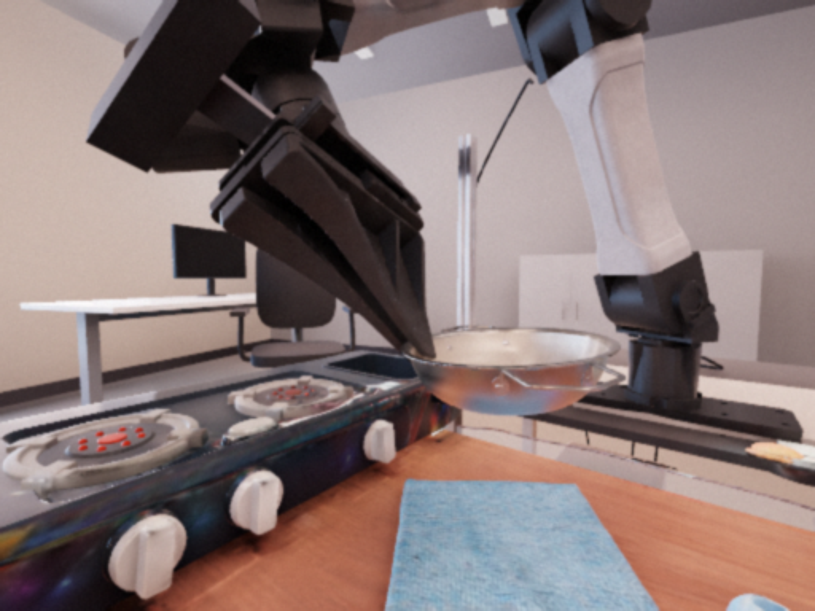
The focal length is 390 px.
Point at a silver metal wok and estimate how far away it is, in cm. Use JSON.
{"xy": [532, 385], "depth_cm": 12.3}
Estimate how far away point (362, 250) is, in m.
0.19
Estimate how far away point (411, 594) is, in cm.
15.3
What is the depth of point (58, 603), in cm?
14.0
